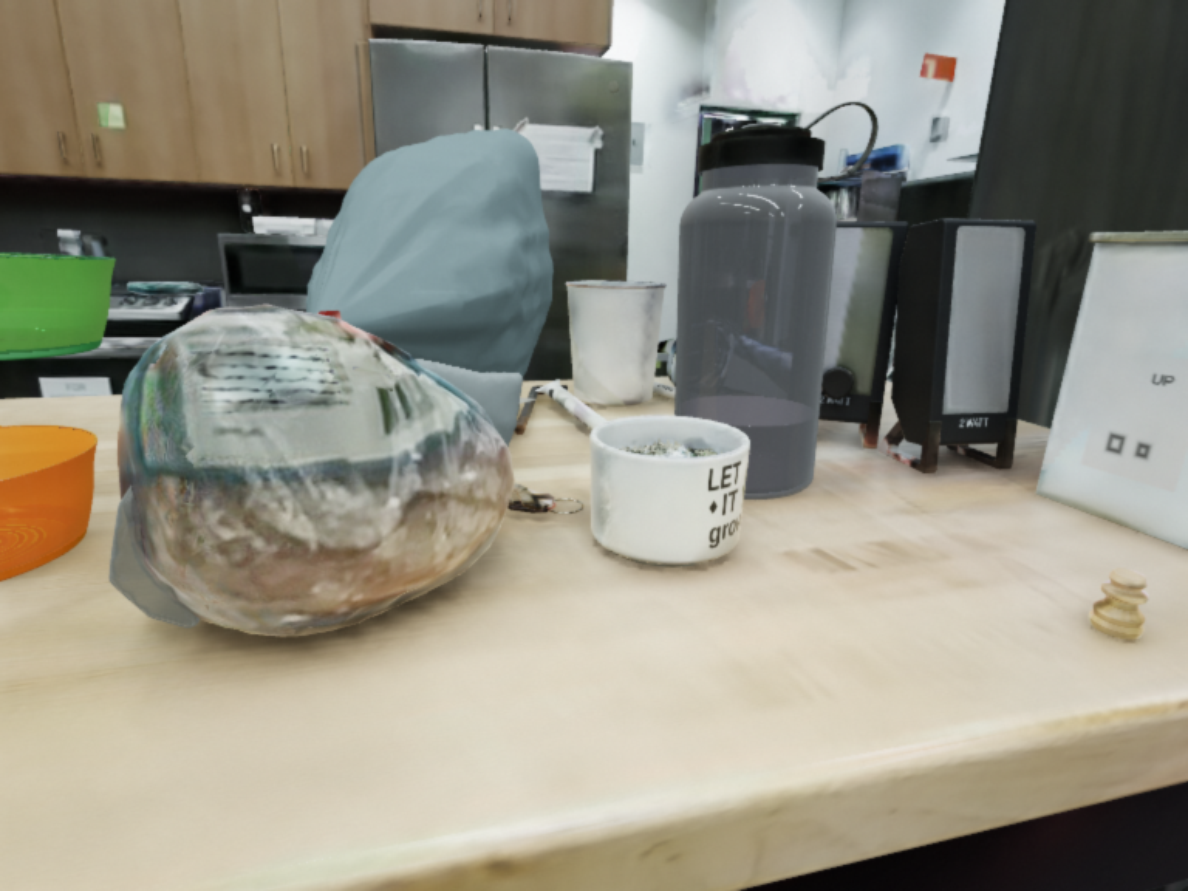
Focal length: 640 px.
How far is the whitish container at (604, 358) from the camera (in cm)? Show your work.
Actual size ≈ 8.4 cm
Edge pixels: (571, 342), (657, 345)
Apparent size = √((657 - 571)² + (345 - 342)²) = 86 px
Distance from the camera = focal length · actual size / apparent size = 640 · 8.4 / 86 = 62.5 cm
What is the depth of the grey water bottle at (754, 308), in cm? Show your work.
Actual size ≈ 19.0 cm
Edge pixels: (749, 499), (759, 164)
Apparent size = √((759 - 749)² + (499 - 164)²) = 335 px
Distance from the camera = focal length · actual size / apparent size = 640 · 19.0 / 335 = 36.3 cm
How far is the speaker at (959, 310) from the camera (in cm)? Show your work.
Actual size ≈ 14.9 cm
Edge pixels: (946, 445), (968, 219)
Apparent size = √((968 - 946)² + (445 - 219)²) = 227 px
Distance from the camera = focal length · actual size / apparent size = 640 · 14.9 / 227 = 42.0 cm
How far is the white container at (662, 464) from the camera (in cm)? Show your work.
Actual size ≈ 7.4 cm
Edge pixels: (590, 486), (743, 495)
Apparent size = √((743 - 590)² + (495 - 486)²) = 153 px
Distance from the camera = focal length · actual size / apparent size = 640 · 7.4 / 153 = 31.0 cm
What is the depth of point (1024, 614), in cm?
27.3
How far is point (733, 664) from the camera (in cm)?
23.7
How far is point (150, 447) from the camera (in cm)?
20.6
